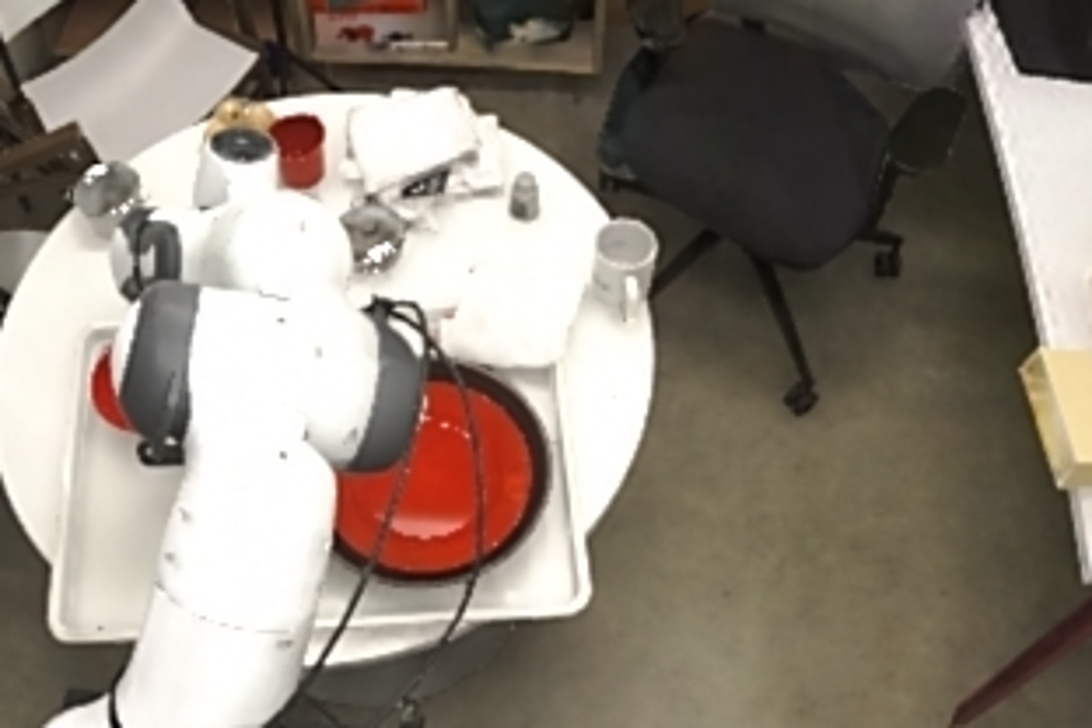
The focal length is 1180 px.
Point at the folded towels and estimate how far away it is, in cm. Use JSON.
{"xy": [414, 120], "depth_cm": 164.1}
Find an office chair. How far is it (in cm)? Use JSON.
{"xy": [757, 103], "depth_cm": 209.4}
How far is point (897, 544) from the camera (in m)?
2.23
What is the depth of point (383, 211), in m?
1.58
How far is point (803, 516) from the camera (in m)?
2.25
